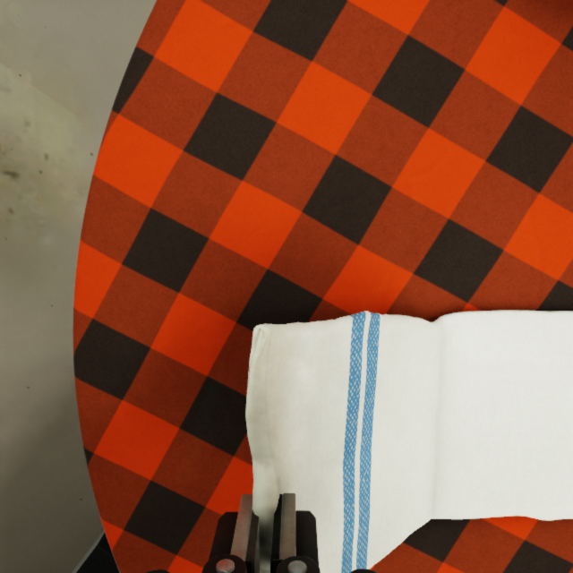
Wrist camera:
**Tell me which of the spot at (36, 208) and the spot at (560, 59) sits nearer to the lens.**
the spot at (560, 59)

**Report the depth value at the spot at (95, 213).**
about 294 mm

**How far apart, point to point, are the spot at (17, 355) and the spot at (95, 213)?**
about 937 mm

